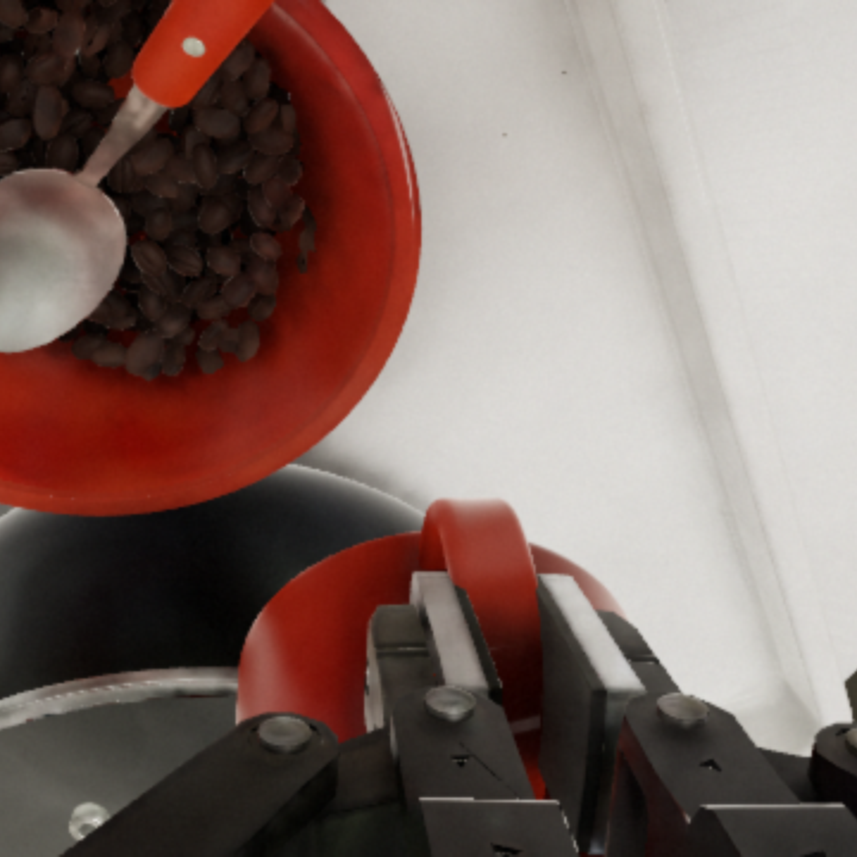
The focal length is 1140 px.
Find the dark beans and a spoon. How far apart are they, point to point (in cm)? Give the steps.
Dark beans: pixel (260, 277), depth ≈ 31.0 cm
Spoon: pixel (72, 260), depth ≈ 31.2 cm
Gap in the image plane ≈ 5.2 cm
Depth gap = 31.2 − 31.0 = 0.2 cm
Total distance = √(gap in the image plane² + depth gap²) = √(5.2² + 0.2²) = 5.2 cm
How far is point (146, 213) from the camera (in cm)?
30.5
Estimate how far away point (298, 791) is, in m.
0.11
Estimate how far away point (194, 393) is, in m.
0.33
